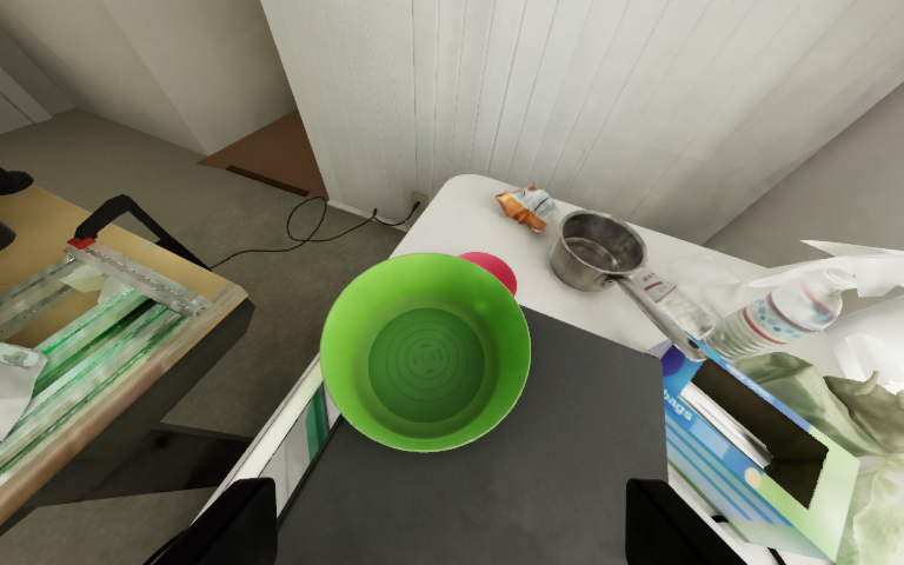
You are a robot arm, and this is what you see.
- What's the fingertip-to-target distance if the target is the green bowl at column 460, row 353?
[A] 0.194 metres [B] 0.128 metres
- [B]
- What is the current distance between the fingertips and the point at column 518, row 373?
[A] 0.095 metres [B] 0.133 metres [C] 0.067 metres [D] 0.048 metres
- [A]
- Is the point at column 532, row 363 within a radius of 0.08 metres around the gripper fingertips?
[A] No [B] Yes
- [A]
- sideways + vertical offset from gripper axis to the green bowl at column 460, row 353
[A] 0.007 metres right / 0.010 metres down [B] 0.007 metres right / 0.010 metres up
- [A]
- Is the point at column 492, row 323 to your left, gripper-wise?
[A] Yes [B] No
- [B]
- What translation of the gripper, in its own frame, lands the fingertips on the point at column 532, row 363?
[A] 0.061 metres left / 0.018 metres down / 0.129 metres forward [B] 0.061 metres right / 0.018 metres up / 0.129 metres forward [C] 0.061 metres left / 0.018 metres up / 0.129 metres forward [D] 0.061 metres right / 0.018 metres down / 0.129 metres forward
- [D]
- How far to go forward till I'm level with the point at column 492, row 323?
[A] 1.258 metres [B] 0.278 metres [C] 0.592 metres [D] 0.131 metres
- [D]
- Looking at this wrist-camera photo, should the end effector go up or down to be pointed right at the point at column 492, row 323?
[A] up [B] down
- [A]
